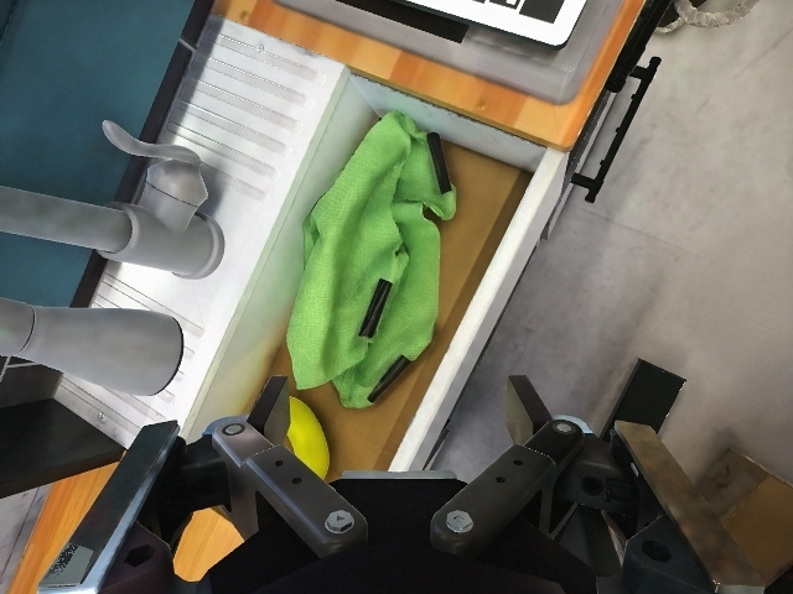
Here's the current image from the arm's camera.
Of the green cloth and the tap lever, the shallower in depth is the tap lever.
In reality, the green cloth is 5 inches wide.
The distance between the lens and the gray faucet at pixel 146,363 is 8 inches.
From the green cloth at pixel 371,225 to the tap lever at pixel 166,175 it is 6 inches.
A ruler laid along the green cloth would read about 10 inches.
